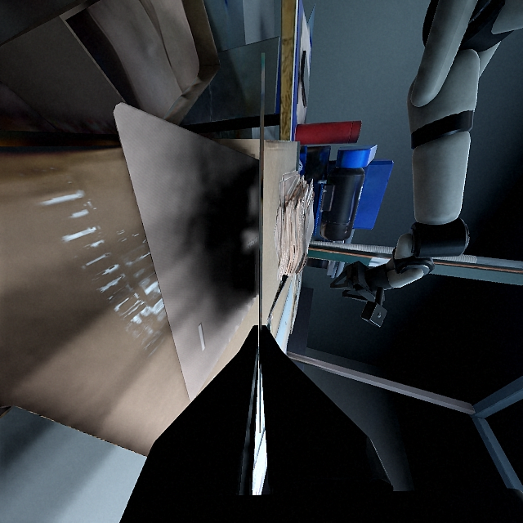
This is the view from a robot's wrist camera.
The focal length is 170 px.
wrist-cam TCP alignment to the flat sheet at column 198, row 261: left: 4.9 cm, up: 3.3 cm
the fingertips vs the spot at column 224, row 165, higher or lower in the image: lower
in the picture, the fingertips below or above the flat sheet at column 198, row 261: below
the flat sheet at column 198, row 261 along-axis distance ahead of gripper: 4.3 cm
